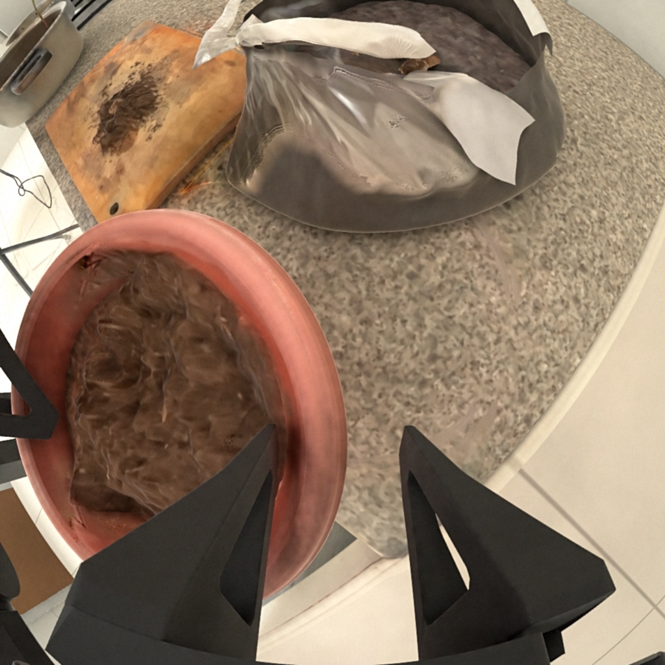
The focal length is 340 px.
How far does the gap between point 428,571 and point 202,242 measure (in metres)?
0.12

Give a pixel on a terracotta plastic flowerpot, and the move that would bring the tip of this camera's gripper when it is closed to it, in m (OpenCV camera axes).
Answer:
(292, 537), offset (-0.015, 0.028, -0.017)

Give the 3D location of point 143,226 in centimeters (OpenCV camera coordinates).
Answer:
(-6.9, -3.9, 10.6)

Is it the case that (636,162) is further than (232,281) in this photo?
Yes

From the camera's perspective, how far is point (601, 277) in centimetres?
19.8

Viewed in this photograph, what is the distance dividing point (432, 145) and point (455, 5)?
210mm

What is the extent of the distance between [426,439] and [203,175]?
0.868 feet

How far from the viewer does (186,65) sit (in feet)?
0.83

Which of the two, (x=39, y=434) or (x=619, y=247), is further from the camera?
(x=619, y=247)

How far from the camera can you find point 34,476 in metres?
0.11

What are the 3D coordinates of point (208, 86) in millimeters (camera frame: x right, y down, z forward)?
(-118, -233, 244)

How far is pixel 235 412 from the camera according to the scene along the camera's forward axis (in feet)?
0.43

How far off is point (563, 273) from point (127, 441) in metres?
0.29

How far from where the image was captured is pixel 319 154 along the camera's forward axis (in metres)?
0.17

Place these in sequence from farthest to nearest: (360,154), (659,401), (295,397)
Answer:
(659,401) > (360,154) > (295,397)

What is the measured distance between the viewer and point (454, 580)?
0.239ft

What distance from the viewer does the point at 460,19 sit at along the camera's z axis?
0.18m

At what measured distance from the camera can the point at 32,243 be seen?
3.373 feet
